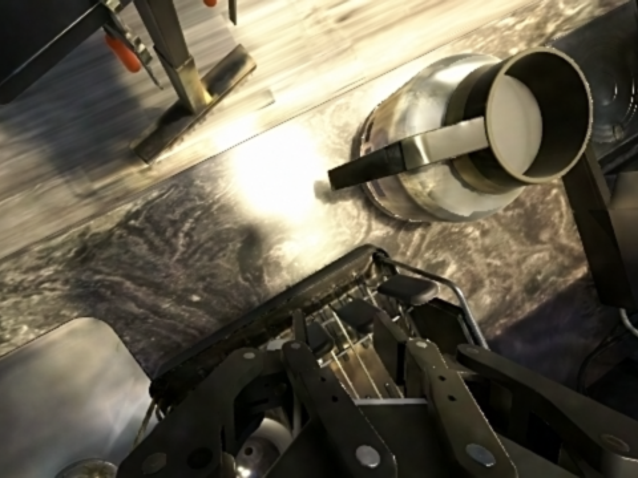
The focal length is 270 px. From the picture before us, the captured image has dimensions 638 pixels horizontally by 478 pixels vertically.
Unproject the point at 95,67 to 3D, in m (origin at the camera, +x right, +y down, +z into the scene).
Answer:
(-0.845, -0.643, 0.961)

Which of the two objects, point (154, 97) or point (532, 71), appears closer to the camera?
point (532, 71)

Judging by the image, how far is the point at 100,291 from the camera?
0.946 ft

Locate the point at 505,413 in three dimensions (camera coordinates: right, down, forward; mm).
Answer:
(67, 64, 105)

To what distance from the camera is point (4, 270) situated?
26.1 cm

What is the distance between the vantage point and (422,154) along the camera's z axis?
0.198 metres

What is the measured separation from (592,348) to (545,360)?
0.099 metres

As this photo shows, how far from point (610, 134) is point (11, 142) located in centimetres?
163.9

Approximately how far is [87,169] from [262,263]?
1089 millimetres

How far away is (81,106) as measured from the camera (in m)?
0.960

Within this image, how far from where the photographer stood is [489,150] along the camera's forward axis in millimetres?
213

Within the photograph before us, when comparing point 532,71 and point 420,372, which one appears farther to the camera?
point 532,71

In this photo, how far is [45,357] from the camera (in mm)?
398

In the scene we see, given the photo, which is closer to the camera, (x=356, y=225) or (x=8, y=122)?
(x=356, y=225)

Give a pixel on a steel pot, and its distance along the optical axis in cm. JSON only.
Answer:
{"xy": [517, 108], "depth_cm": 31.0}

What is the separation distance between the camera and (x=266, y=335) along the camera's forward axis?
32.7 cm

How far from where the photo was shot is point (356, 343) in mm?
311

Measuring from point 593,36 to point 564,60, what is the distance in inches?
12.79
